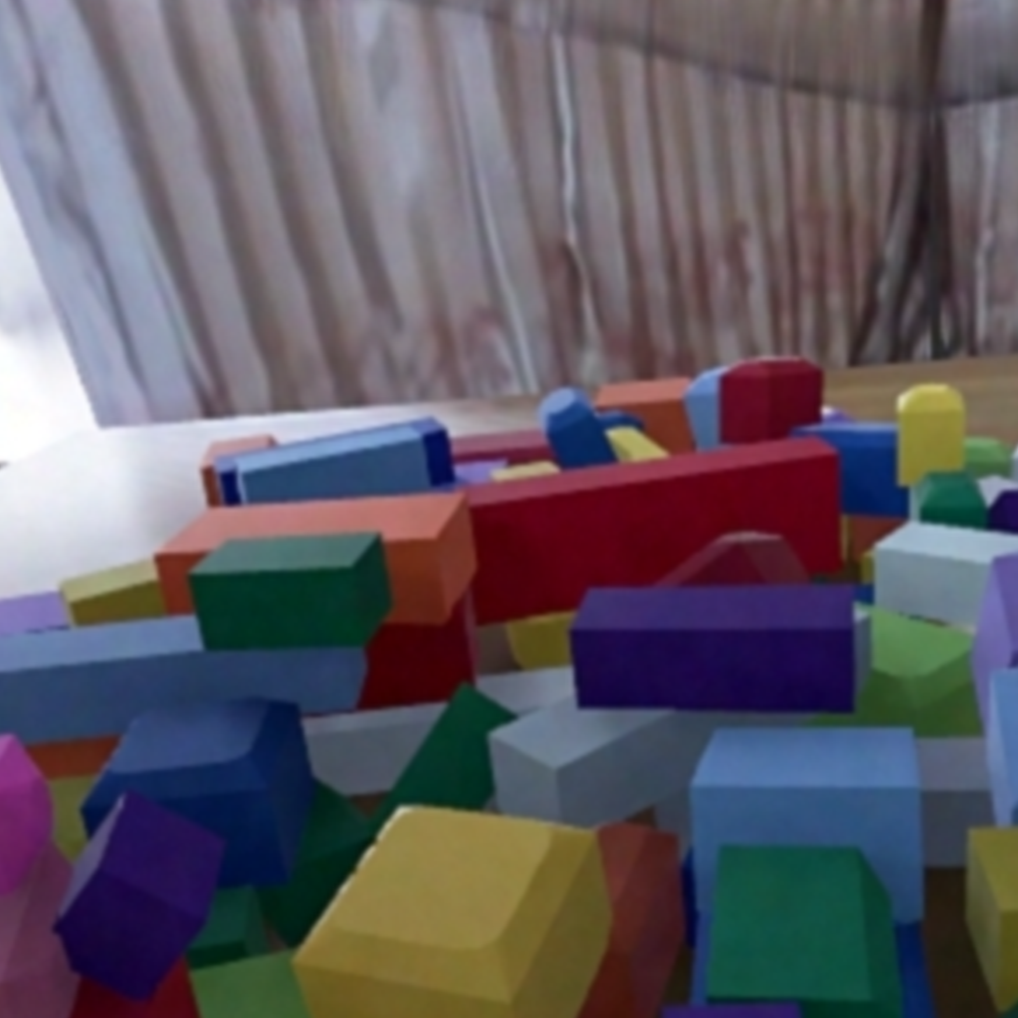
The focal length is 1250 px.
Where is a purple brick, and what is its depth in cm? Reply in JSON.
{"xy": [138, 925], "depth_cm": 8.2}
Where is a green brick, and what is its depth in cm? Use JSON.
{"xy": [795, 928], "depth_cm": 8.0}
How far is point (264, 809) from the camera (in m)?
0.106
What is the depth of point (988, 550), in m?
0.142
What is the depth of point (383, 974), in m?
0.081
